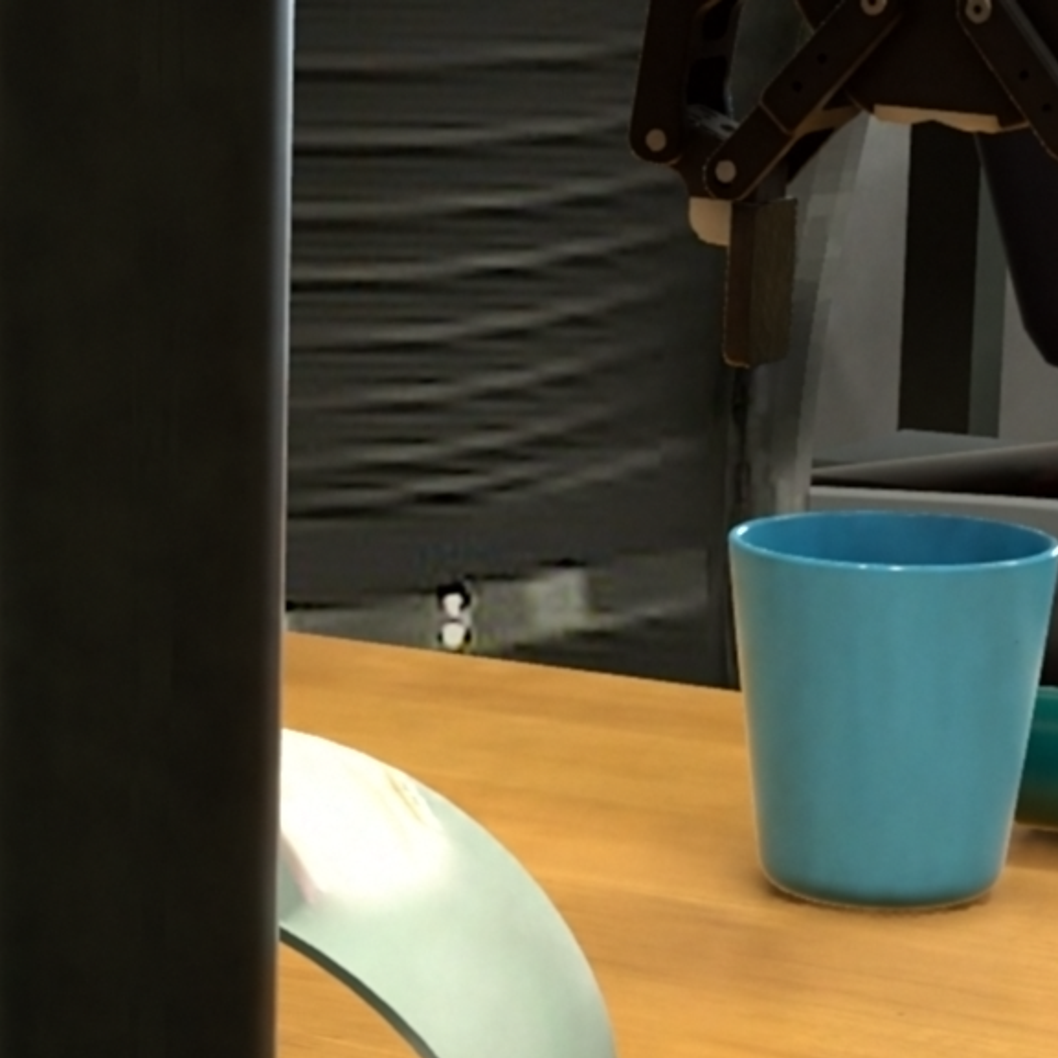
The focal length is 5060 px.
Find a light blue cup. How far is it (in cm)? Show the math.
Location: (875, 763)
Edge pixels: (743, 709), (1032, 709)
Span in pixels = 1032 - 743 = 289 px
Physical span ≈ 6.6 cm
Distance = focal length * physical span / span in pixels = 5060 * 6.6 / 289 = 115.6 cm
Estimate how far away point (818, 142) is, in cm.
117.9
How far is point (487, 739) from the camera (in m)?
1.357
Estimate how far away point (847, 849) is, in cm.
116.7
